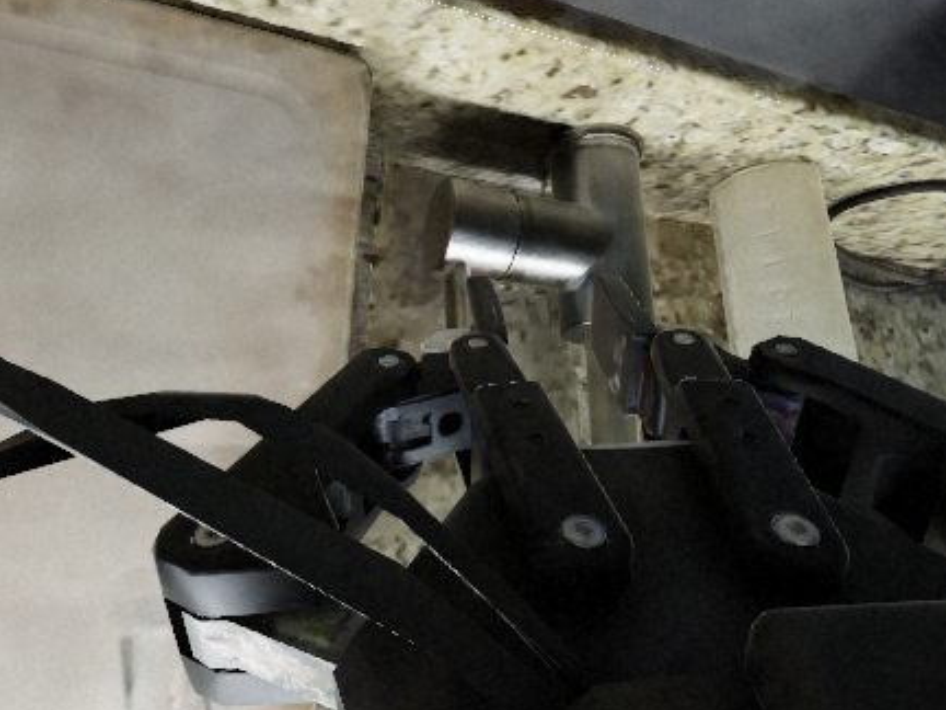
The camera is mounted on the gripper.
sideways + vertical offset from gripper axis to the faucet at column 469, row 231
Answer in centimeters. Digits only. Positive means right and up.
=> (-1.1, -1.6)
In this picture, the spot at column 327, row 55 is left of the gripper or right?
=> left
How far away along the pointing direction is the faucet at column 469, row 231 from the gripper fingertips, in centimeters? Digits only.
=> 11.2
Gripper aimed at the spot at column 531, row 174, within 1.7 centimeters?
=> no
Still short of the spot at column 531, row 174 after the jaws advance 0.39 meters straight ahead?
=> no
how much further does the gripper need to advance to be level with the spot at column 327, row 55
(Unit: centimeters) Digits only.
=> 12.7
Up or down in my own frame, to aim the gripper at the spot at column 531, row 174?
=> down
